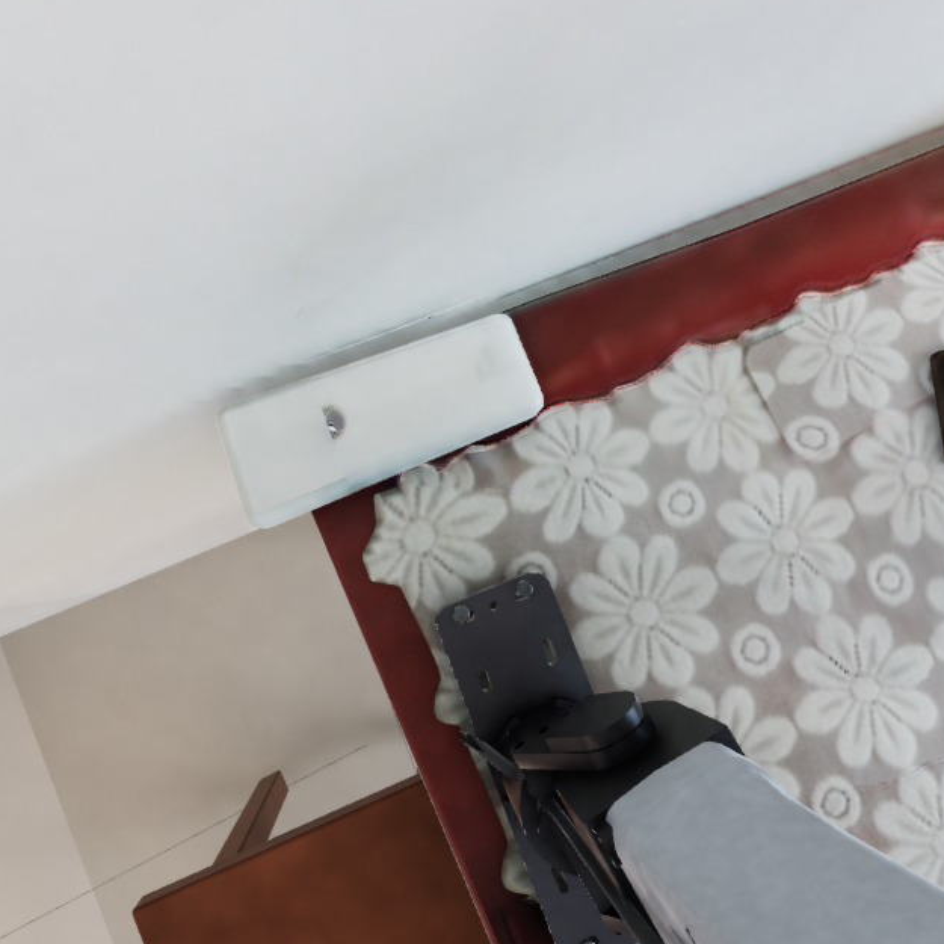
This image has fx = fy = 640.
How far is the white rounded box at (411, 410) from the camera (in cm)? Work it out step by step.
Actual size ≈ 18.7 cm
Edge pixels: (231, 472), (531, 369)
Size in the image = √((531 - 231)² + (472 - 369)²) = 317 px
Depth = focal length · actual size / size in the image = 640 · 18.7 / 317 = 37.8 cm
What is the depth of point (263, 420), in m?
0.374
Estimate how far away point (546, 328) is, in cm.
42.0
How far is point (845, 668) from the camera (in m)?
0.393
